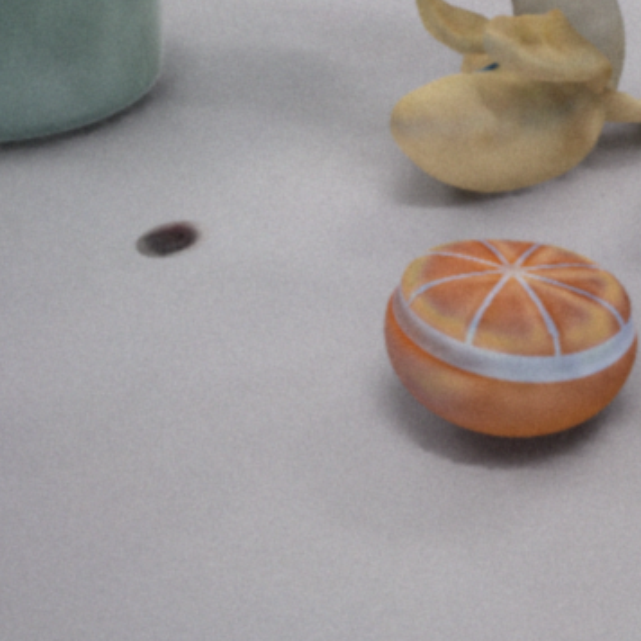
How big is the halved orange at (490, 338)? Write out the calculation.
Real size ≈ 5.9 cm
Endpoints: (385, 338), (636, 338)
Size in the image = 636 - 385 = 251 px
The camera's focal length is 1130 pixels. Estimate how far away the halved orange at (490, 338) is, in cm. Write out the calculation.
Depth = focal length · real size / size in the image = 1130 · 5.9 / 251 = 26.6 cm
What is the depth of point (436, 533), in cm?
24.8
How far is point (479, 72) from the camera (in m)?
0.38
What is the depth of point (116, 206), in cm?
38.6
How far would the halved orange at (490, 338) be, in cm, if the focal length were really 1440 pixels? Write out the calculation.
Depth = focal length · real size / size in the image = 1440 · 5.9 / 251 = 33.8 cm
